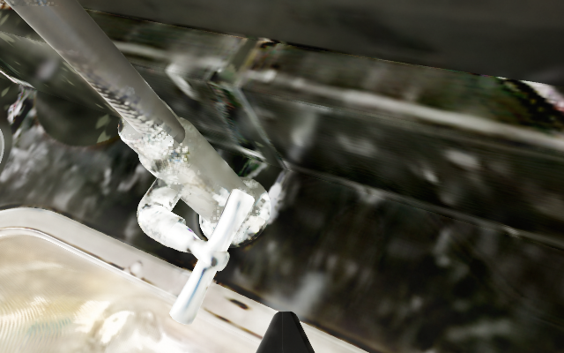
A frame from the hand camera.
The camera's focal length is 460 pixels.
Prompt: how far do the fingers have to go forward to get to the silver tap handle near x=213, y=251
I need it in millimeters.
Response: The silver tap handle near x=213, y=251 is 73 mm ahead.

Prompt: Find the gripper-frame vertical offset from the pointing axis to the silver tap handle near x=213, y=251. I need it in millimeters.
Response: The TCP, moving up or down in the gripper's frame to center on the silver tap handle near x=213, y=251, needs to go 29 mm down.

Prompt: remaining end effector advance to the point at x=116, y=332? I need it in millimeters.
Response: 269 mm along the approach axis.

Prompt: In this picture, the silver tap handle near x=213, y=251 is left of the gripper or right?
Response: Left, judging by the image.

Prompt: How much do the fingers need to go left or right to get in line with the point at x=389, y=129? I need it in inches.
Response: Roughly 1.6 in to the right for the point at x=389, y=129.

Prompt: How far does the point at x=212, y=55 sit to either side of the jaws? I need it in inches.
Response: Best guess: 1.3 in to the left.

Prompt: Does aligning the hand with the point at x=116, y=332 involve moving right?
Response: Nope.

